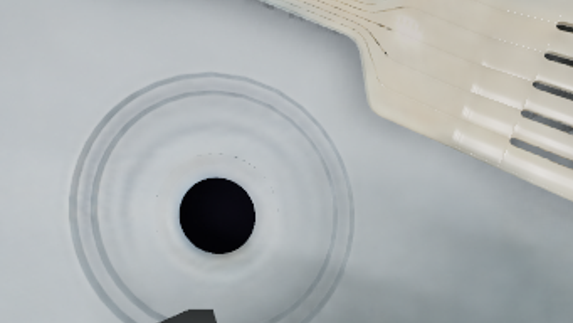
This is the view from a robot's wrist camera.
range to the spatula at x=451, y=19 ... 10.7 centimeters.
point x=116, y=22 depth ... 11.4 centimeters.
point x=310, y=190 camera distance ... 12.2 centimeters.
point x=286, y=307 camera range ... 12.6 centimeters.
